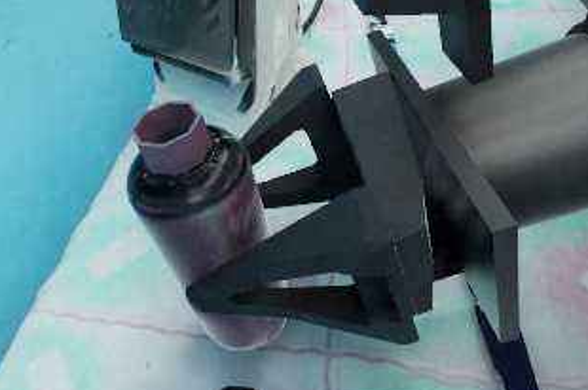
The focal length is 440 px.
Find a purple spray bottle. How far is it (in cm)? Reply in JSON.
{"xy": [194, 163], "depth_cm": 13.9}
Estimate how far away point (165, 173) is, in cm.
13.9
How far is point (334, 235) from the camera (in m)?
0.125
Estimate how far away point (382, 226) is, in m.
0.117
